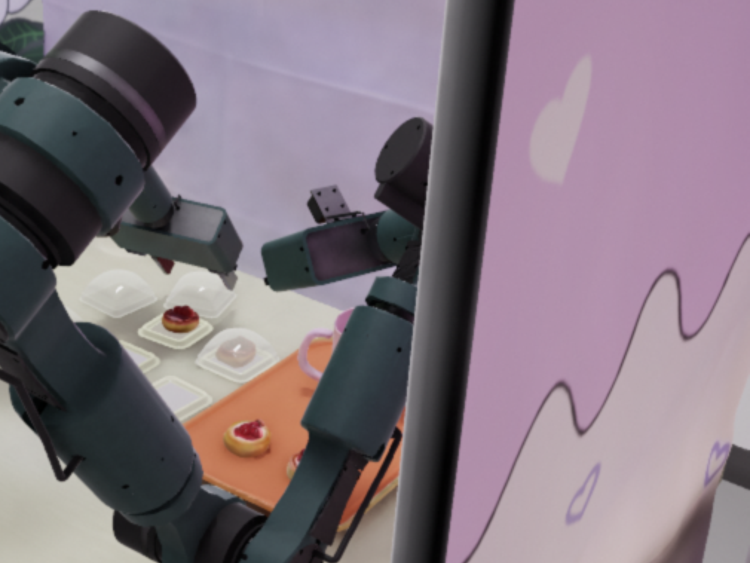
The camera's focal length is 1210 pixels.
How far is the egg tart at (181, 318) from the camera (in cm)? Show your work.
Actual span ≈ 4.3 cm
Edge pixels: (161, 318), (199, 318)
Span in the image = 199 - 161 = 38 px
Depth = focal length · actual span / span in the image = 1210 · 4.3 / 38 = 136.9 cm
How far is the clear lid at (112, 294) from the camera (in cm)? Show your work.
Actual span ≈ 7.1 cm
Edge pixels: (89, 305), (143, 280)
Span in the image = √((143 - 89)² + (305 - 280)²) = 60 px
Depth = focal length · actual span / span in the image = 1210 · 7.1 / 60 = 143.2 cm
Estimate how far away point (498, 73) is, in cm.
42.5
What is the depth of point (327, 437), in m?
0.783
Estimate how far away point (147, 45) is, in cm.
57.6
